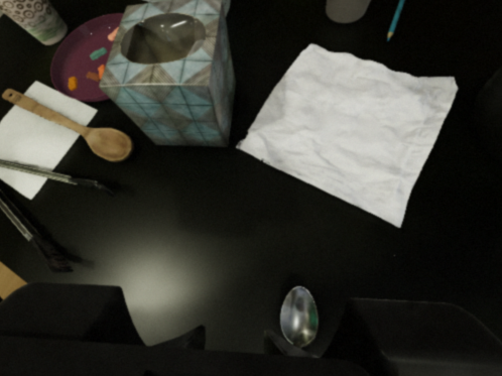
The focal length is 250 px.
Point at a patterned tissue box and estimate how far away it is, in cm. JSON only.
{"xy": [166, 75], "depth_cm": 22.5}
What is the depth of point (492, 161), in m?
0.273
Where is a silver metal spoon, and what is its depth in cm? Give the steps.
Location: (298, 335)
Opposite edges: (280, 317), (318, 317)
Span in pixels = 318 - 280 = 38 px
Real span ≈ 3.7 cm
Depth = focal length * real span / span in pixels = 250 * 3.7 / 38 = 24.3 cm
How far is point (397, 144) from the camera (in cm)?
29.2
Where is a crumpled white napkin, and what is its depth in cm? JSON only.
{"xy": [377, 121], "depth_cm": 30.9}
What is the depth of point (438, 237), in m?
0.256
